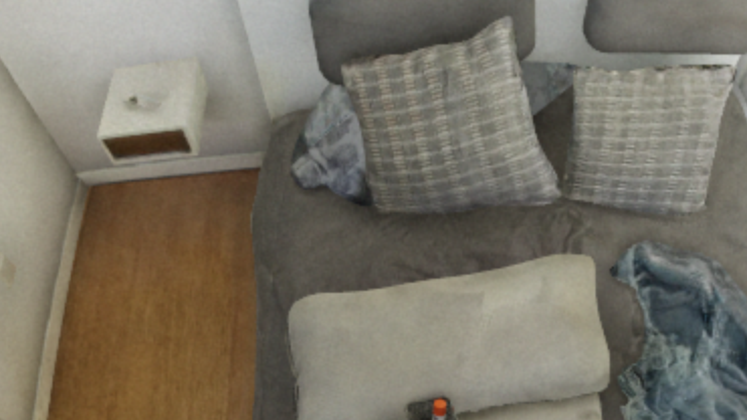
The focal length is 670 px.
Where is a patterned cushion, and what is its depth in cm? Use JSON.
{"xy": [661, 120], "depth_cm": 170.8}
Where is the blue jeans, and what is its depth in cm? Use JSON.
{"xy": [697, 388], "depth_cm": 149.9}
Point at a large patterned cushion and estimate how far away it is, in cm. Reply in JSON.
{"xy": [465, 99], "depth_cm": 162.4}
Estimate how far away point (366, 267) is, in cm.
183.0
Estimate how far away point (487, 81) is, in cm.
159.3
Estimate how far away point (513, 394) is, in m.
1.419
